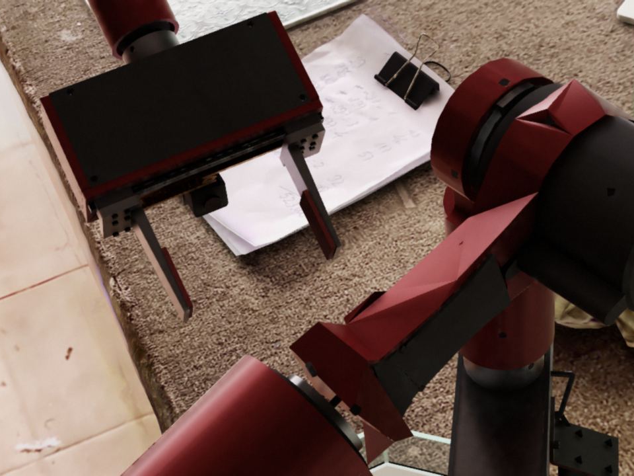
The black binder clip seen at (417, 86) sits 1151 millimeters from the camera.
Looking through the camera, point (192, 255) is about 1073 millimeters away.
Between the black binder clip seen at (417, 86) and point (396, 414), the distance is 617 millimeters.
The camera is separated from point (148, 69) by 950 millimeters.
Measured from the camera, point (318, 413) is 528 millimeters away.
